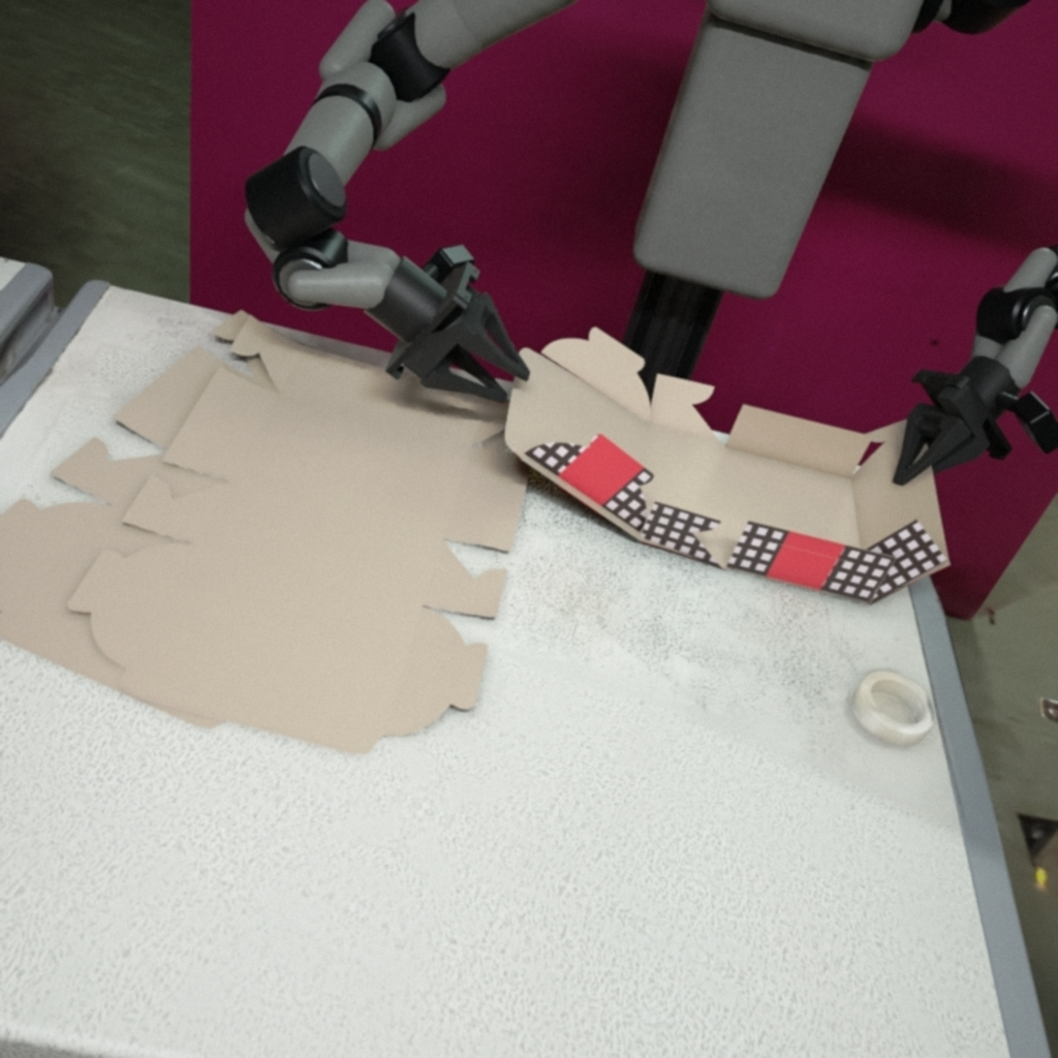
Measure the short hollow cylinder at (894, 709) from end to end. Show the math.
Actual size ≈ 6.2 cm
Opposite edges: (858, 685), (928, 732)
Size in pixels = √((928 − 858)² + (732 − 685)²) = 84 px
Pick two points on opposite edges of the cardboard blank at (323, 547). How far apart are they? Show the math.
Actual size ≈ 29.6 cm
Opposite edges: (141, 489), (498, 604)
Size in pixels = √((498 − 141)² + (604 − 489)²) = 375 px
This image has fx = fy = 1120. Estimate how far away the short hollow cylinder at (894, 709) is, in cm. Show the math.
Distance = focal length × actual size / size in pixels = 1120 × 6.2 / 84 = 82.7 cm
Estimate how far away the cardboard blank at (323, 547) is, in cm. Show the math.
Distance = focal length × actual size / size in pixels = 1120 × 29.6 / 375 = 88.4 cm
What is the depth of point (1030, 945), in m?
1.802
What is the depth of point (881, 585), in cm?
96.9
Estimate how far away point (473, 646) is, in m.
0.835
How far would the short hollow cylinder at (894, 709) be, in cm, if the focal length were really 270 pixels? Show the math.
Distance = focal length × actual size / size in pixels = 270 × 6.2 / 84 = 19.9 cm
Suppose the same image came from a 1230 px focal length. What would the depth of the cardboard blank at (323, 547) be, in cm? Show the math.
Distance = focal length × actual size / size in pixels = 1230 × 29.6 / 375 = 97.1 cm
